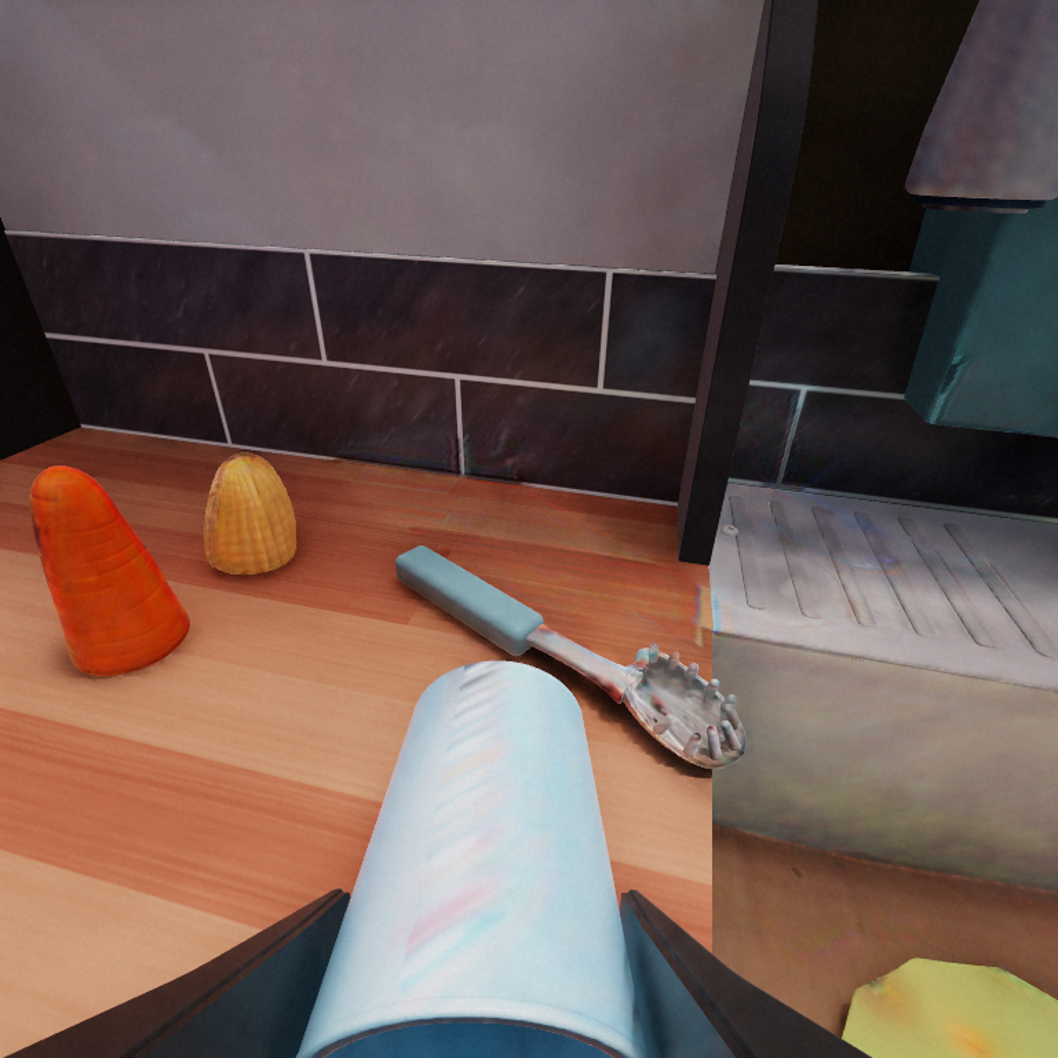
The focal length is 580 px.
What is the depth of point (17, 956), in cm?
10.9
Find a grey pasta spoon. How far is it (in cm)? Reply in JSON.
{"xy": [703, 736], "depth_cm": 15.4}
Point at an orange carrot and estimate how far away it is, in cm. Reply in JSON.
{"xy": [110, 576], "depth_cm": 15.6}
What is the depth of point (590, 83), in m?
0.19
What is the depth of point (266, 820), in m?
0.13
